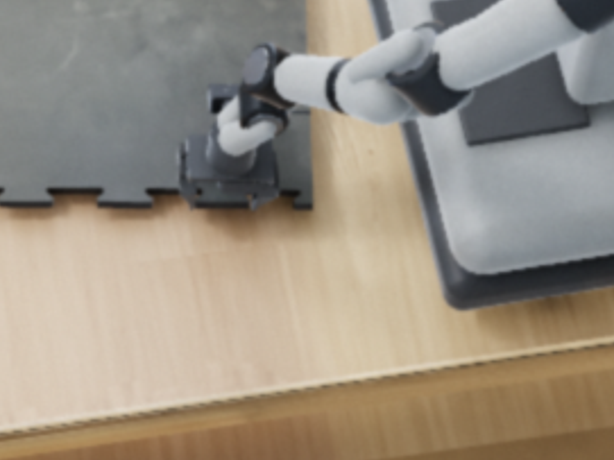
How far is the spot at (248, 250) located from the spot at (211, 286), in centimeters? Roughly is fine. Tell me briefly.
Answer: Around 7cm, point to point.
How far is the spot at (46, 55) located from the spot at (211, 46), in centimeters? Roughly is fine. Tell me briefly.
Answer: Around 20cm, point to point.
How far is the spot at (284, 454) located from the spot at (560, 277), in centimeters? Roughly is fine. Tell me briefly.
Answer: Around 39cm, point to point.
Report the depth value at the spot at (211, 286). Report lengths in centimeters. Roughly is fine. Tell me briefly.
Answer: Depth: 416cm.
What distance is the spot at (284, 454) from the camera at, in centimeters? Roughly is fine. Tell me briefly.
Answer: Approximately 406cm.
